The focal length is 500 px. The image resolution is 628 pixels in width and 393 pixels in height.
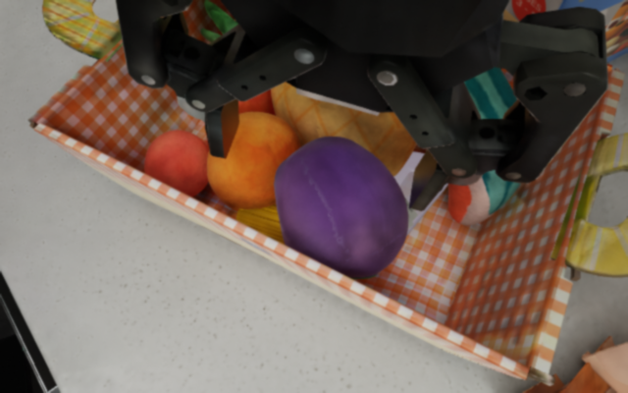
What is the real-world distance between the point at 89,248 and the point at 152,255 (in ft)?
0.138

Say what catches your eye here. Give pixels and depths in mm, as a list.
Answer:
- purple plush [327, 201]: 221 mm

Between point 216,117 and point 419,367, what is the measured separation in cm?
19.0

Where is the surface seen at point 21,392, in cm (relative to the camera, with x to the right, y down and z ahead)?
(-60.3, 40.3, 102.0)

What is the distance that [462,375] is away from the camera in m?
0.288

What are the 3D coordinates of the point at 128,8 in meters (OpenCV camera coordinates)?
(-0.056, -0.056, 0.149)

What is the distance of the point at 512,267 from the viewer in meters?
0.255

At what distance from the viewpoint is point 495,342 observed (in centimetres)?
23.0

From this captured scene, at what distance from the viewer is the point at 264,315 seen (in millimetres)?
303

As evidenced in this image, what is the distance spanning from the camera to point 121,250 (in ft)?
1.061

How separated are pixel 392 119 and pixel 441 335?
0.126m

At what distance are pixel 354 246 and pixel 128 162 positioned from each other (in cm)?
16.7

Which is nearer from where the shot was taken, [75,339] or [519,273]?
[519,273]

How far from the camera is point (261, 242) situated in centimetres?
21.6

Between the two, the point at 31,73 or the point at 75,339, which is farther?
the point at 31,73

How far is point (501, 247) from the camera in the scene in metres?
0.280

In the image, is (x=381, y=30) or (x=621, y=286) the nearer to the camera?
(x=381, y=30)

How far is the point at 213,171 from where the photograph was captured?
28.0 centimetres
